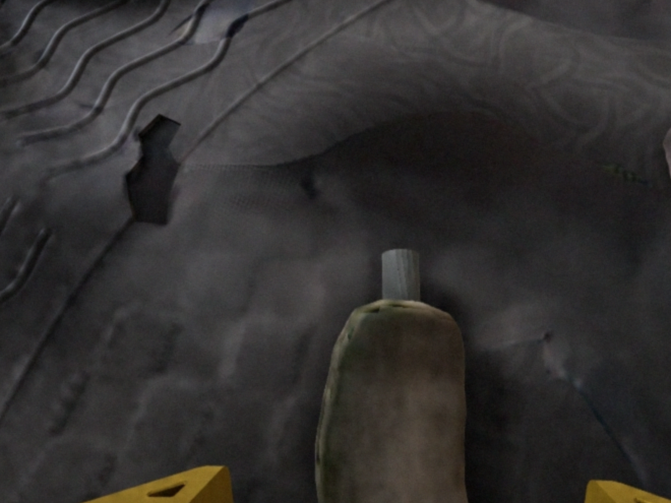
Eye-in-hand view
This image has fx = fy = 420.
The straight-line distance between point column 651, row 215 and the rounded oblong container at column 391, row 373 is 10.0 cm.
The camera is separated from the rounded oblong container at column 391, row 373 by 10.1 cm.
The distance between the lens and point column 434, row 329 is 10.1 cm.
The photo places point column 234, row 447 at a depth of 12.1 cm.
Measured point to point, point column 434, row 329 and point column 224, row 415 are 6.6 cm apart.
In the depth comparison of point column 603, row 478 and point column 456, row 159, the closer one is point column 603, row 478.
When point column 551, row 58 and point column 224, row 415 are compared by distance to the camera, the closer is point column 224, row 415.
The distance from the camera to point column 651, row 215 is 12.4 cm.
